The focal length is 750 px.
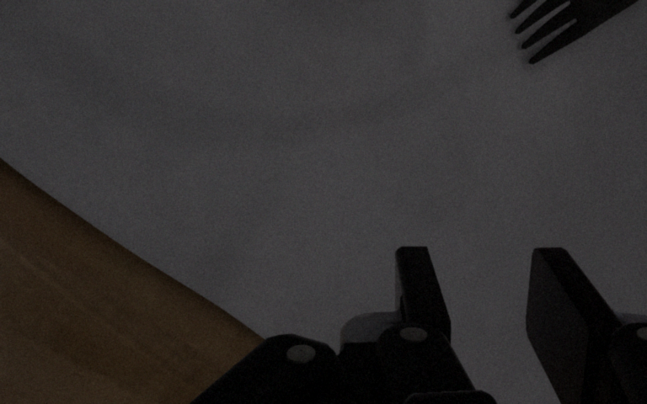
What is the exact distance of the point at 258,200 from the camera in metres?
0.25

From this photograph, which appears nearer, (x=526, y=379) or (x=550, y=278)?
(x=550, y=278)

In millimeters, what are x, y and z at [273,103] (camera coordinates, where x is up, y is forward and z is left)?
(32, 240, 16)

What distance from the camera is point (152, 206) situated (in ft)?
0.77

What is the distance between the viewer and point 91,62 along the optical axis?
0.716 ft

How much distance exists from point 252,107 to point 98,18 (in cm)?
5.3

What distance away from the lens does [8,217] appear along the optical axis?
0.24m

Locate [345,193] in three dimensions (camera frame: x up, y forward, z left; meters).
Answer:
(0.003, 0.259, -0.008)

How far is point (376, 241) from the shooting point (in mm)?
267

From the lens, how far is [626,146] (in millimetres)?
286

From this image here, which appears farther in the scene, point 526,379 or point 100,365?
point 526,379

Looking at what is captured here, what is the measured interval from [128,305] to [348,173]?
88 mm

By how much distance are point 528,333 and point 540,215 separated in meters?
0.12

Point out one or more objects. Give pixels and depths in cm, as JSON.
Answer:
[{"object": "black plastic fork", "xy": [588, 12], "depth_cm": 26.3}]

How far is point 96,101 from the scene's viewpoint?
0.22 meters

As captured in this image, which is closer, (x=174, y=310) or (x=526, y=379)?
(x=174, y=310)

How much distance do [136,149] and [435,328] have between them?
13.0 cm

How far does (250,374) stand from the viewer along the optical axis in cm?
11.1
